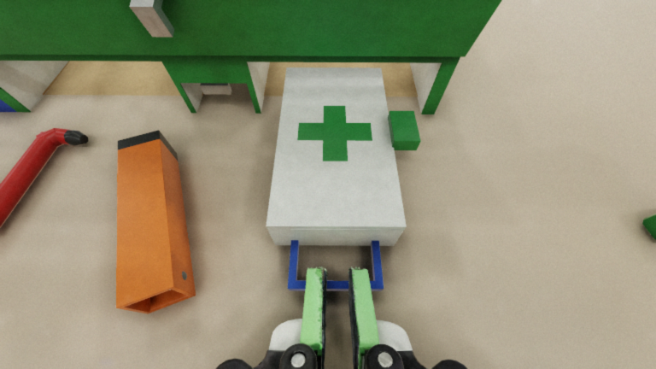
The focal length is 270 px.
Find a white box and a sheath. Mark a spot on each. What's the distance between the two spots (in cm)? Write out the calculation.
White box: pixel (346, 193), depth ≈ 14.0 cm
Sheath: pixel (143, 269), depth ≈ 12.3 cm
Offset in the image plane ≈ 10.0 cm
Depth offset = 14.0 - 12.3 = 1.7 cm
Distance = √(offset in the image plane² + depth offset²) = √(10.0² + 1.7²) = 10.1 cm
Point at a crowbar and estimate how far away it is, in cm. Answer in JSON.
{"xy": [32, 155], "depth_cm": 17.4}
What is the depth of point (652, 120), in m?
0.207
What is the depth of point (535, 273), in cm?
14.7
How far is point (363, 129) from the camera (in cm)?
16.3
